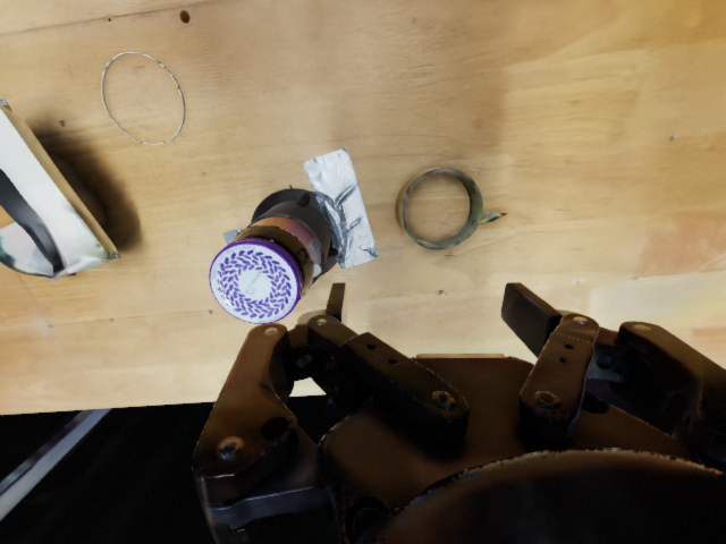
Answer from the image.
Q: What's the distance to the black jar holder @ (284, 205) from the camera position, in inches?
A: 11.4
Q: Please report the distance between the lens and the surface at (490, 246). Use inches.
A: 13.1
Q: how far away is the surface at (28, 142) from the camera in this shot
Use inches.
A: 9.6
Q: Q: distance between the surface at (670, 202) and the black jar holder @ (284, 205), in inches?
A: 16.0
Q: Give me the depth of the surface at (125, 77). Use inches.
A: 11.1
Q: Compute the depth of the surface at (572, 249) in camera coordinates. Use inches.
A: 13.1
